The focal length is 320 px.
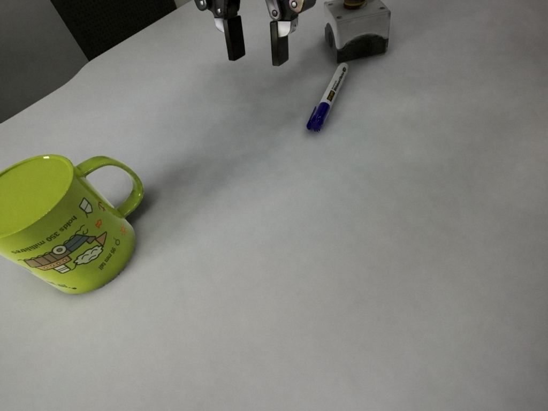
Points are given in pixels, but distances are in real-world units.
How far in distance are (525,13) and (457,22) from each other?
9.4 centimetres

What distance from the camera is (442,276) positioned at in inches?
9.81

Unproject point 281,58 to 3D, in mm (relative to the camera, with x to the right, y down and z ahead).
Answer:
(7, -138, 297)

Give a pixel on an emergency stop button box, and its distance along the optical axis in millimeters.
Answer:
(350, 32), 426 millimeters

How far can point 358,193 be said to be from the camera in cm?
31.1

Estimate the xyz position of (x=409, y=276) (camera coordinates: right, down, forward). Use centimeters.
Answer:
(10.8, 5.7, 25.3)

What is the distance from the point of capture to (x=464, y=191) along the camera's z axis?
294mm

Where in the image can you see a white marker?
(332, 94)

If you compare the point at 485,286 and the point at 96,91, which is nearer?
the point at 485,286

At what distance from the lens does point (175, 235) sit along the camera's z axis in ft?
1.033

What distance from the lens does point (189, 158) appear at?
0.383 metres

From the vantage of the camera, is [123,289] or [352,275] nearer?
[352,275]

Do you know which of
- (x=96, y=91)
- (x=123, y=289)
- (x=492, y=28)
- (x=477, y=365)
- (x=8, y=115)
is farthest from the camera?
(x=8, y=115)

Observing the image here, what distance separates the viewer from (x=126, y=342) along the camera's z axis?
10.08 inches

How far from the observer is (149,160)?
0.392m

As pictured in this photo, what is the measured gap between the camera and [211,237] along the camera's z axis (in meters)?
0.307

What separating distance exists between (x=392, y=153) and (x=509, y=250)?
139 mm

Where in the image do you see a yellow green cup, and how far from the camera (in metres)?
(41,206), 0.230 metres

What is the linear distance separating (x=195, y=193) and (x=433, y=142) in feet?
0.861
